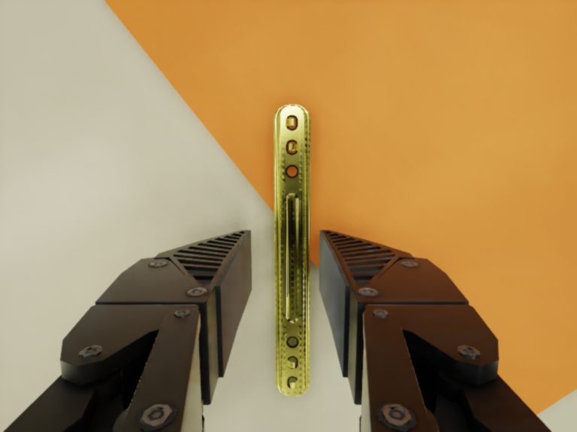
1. Which is at less depth: the surface at x=171, y=274 or the surface at x=67, y=154?
The surface at x=171, y=274.
2. Which is at less depth: the surface at x=325, y=392 or the surface at x=237, y=274?
The surface at x=237, y=274.
3. For this image, determine the depth of the gold metal bar seen at x=290, y=316. Measure in m.
0.16 metres.
4. Estimate how far from the lens the surface at x=529, y=196 is. Measure in m.
0.15 metres.
5. Kindly provide the distance between the surface at x=252, y=201 and the gold metal bar seen at x=290, y=316. Measure in m.
0.06 metres.
6. The surface at x=237, y=274 from the surface at x=67, y=154, distance (m)?
0.11 metres.
7. Is the surface at x=506, y=286 less than 0.1 metres from the camera?
No.
